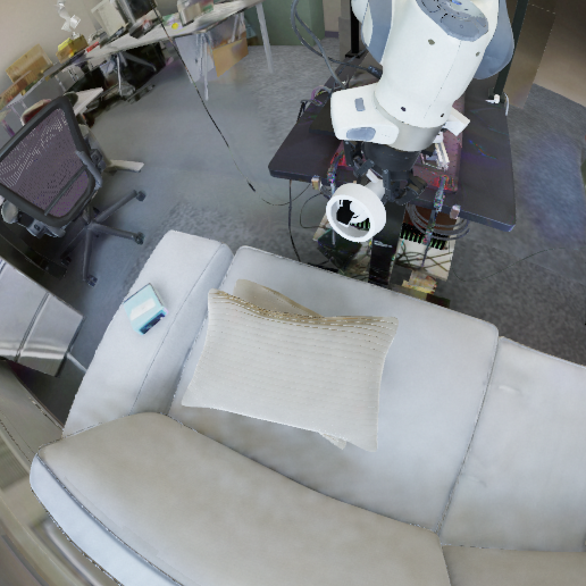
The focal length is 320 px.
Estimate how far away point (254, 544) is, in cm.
46.4
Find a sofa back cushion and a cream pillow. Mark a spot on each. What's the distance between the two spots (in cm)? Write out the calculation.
Sofa back cushion: pixel (199, 534), depth: about 44.7 cm
Cream pillow: pixel (239, 365), depth: about 61.3 cm
Difference across the image: about 29.3 cm
Depth difference = 61.3 - 44.7 = 16.6 cm
Straight-line distance = sqrt(difference across the image^2 + depth difference^2) = sqrt(29.3^2 + 16.6^2) = 33.7 cm
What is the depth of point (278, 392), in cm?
60.3
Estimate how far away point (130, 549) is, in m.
0.37
